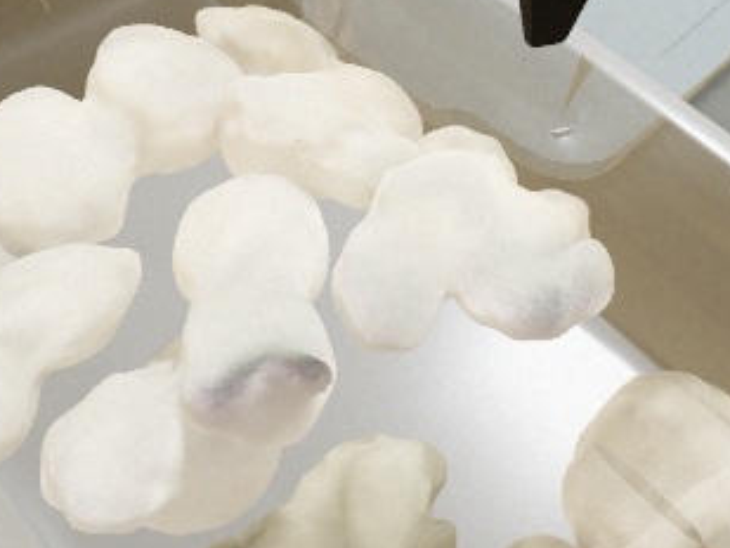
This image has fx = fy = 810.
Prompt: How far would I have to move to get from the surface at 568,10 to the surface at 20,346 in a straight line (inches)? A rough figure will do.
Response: 8 inches

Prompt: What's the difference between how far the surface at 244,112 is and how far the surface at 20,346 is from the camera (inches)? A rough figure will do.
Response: 2 inches

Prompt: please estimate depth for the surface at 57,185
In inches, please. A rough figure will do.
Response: 13 inches

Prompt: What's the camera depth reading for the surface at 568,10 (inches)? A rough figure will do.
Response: 8 inches

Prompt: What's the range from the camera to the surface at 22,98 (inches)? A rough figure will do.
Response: 13 inches

